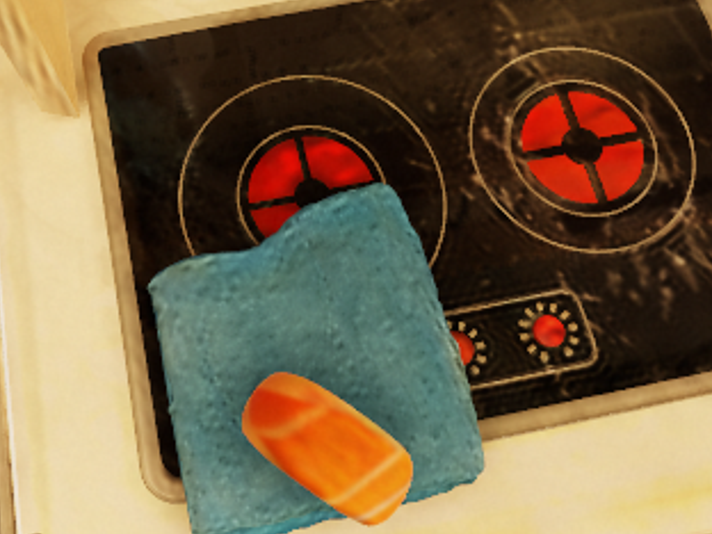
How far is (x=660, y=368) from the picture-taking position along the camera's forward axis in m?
0.30

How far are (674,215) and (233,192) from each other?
175 mm

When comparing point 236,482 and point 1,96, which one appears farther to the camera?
point 1,96

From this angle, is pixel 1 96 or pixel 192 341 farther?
pixel 1 96

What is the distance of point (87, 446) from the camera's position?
0.846 feet

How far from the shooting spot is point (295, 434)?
0.765ft

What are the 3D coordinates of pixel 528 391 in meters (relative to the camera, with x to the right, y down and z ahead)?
(0.061, 0.045, 0.287)

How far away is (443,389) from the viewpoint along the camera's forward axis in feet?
0.89

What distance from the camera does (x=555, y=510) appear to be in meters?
0.28

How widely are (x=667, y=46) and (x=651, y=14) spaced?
0.64 inches

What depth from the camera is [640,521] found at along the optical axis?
0.29 metres

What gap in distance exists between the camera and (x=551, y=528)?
0.28 metres

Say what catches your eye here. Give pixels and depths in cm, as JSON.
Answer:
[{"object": "salmon sushi", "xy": [290, 437], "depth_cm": 23.3}]

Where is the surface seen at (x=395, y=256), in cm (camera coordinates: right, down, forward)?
(1.3, -0.5, 27.9)

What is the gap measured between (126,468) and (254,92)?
15.8 centimetres

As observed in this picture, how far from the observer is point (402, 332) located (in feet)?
0.90

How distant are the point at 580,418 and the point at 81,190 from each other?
210 millimetres
